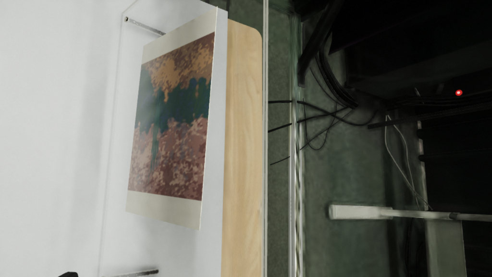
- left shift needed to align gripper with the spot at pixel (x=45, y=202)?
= yes
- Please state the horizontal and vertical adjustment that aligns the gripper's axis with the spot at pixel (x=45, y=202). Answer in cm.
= left by 21.2; down by 9.8
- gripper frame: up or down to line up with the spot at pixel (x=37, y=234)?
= down
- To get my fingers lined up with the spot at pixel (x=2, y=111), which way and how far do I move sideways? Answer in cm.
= left by 25.0
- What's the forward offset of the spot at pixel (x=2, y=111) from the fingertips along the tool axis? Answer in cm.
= 23.9
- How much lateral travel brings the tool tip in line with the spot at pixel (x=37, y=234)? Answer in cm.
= left by 21.6
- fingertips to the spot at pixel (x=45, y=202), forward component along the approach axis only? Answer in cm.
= 21.8
